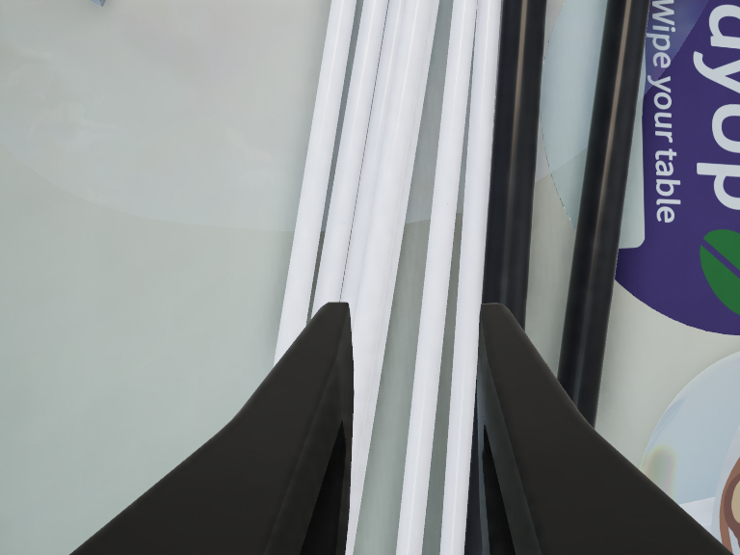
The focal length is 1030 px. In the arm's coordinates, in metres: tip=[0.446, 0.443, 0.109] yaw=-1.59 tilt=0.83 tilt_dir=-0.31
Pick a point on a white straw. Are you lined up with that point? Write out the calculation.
White straw: at (354, 118)
Spot straight below the gripper: (271, 355)
Offset right in the image ≈ 0.018 m
Offset up in the image ≈ 0.057 m
Image right, in the arm's axes = (cos(yaw), sin(yaw)) = (cos(-1.59), sin(-1.59)) = (-0.019, -1.000)
Image up, in the arm's axes = (-sin(yaw), cos(yaw)) = (1.000, -0.019)
Move = offset right · image right + offset up · image up = 0.018 · (-0.019, -1.000) + 0.057 · (1.000, -0.019) = (0.057, -0.019) m
New position = tip + move = (0.446, 0.443) + (0.057, -0.019) = (0.503, 0.424) m
Distance to move = √(0.057² + (-0.019)²) = 0.060 m
Lined up (within 0.02 m)? 0.060 ≥ 0.02, so no
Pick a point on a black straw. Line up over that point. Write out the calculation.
Black straw: at (611, 86)
Spot straight below the gripper: (271, 355)
Offset right in the image ≈ 0.085 m
Offset up in the image ≈ 0.070 m
Image right, in the arm's axes = (cos(yaw), sin(yaw)) = (cos(-1.59), sin(-1.59)) = (-0.019, -1.000)
Image up, in the arm's axes = (-sin(yaw), cos(yaw)) = (1.000, -0.019)
Move = offset right · image right + offset up · image up = 0.085 · (-0.019, -1.000) + 0.070 · (1.000, -0.019) = (0.068, -0.086) m
New position = tip + move = (0.446, 0.443) + (0.068, -0.086) = (0.514, 0.357) m
Distance to move = √(0.068² + (-0.086)²) = 0.110 m
Already lined up (within 0.02 m)? 0.110 ≥ 0.02, so no
